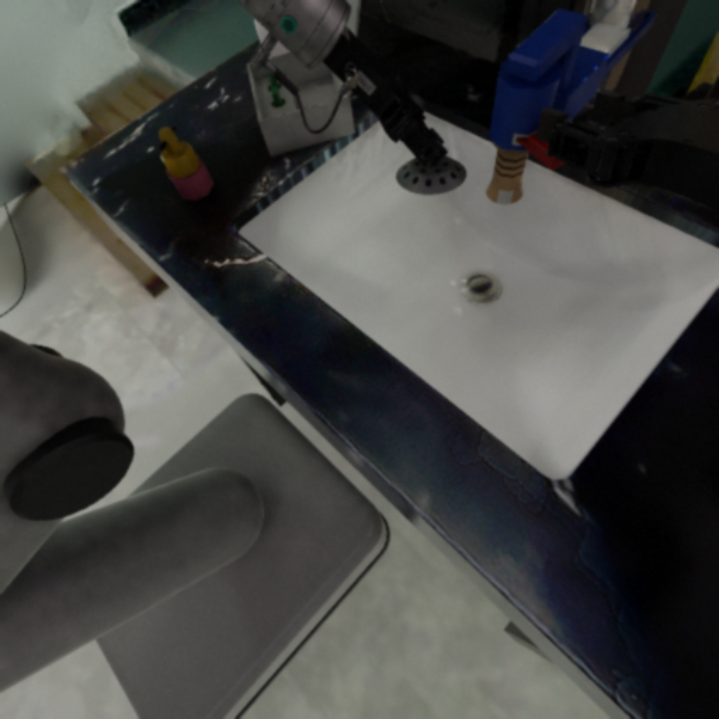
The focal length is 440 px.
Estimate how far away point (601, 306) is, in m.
0.535
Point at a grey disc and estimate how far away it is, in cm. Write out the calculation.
Location: (420, 184)
Edges: (396, 177), (466, 174)
Span in pixels = √((466 − 396)² + (177 − 174)²) = 70 px
Actual span ≈ 7.4 cm
Depth = focal length × actual span ÷ span in pixels = 440 × 7.4 ÷ 70 = 46.5 cm
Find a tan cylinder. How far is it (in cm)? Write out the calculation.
Location: (502, 186)
Edges: (492, 173), (522, 177)
Span in pixels = √((522 − 492)² + (177 − 173)²) = 30 px
Actual span ≈ 2.7 cm
Depth = focal length × actual span ÷ span in pixels = 440 × 2.7 ÷ 30 = 39.6 cm
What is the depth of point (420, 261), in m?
0.627
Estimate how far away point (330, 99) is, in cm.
58.0
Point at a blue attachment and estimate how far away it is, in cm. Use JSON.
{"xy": [521, 82], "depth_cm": 32.2}
